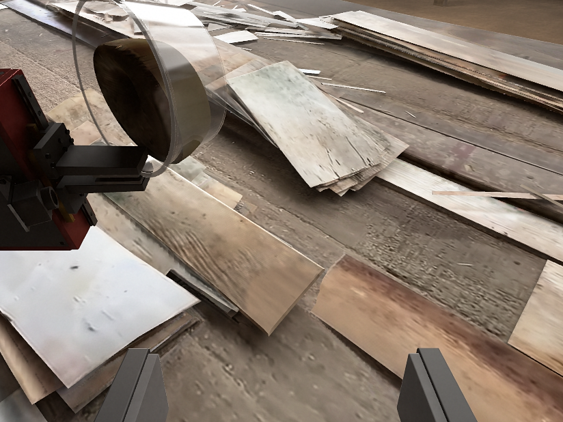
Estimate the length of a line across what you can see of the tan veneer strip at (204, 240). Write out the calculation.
Physical size ≈ 9.9 cm
Opposite edges: (185, 263), (232, 208)
Size in pixels = √((232 − 185)² + (263 − 208)²) = 72 px
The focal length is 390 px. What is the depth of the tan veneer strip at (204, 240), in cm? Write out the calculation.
Distance from the camera = focal length × physical size ÷ size in pixels = 390 × 9.9 ÷ 72 = 53.6 cm
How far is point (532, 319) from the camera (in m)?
0.43
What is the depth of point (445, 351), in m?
0.40
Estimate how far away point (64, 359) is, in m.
0.39
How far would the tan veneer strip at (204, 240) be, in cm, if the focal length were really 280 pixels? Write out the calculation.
Distance from the camera = focal length × physical size ÷ size in pixels = 280 × 9.9 ÷ 72 = 38.5 cm
